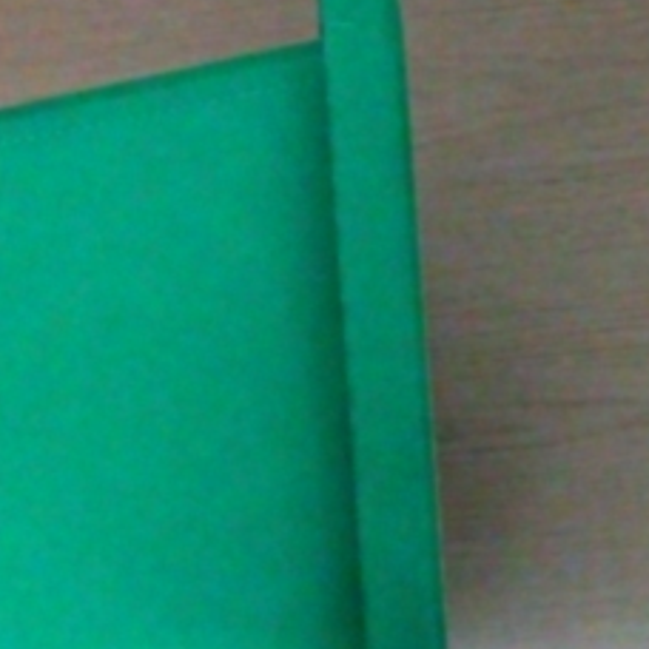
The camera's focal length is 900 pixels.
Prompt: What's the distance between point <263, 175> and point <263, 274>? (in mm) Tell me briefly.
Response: Measured in 3D, the distance from point <263, 175> to point <263, 274> is 16 mm.

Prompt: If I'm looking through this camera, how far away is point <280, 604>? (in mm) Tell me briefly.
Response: From the lens, point <280, 604> is about 145 mm away.

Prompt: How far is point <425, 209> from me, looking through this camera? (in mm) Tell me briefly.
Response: From where the picture was taken, point <425, 209> is about 561 mm away.

